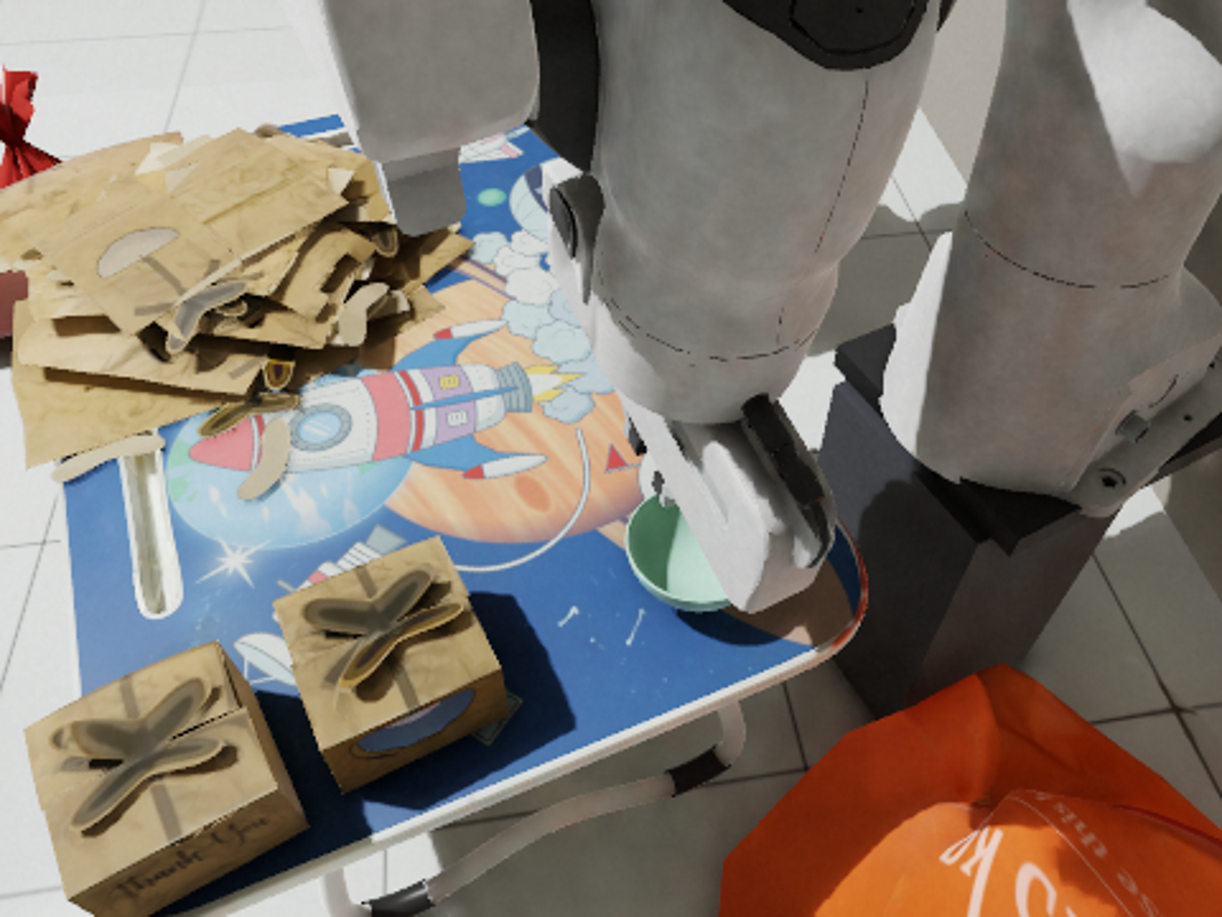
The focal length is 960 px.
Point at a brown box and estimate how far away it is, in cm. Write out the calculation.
Position in the image: (182, 739)
Endpoints: (111, 682), (199, 886)
Size in pixels = √((199 − 111)² + (886 − 682)²) = 222 px
Real size ≈ 9.5 cm
Distance = focal length × real size / size in pixels = 960 × 9.5 / 222 = 41.1 cm
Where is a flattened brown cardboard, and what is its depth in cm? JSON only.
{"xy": [151, 250], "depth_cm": 60.1}
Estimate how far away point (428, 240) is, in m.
0.689
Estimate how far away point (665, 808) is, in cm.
70.1
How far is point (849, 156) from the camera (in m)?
0.251
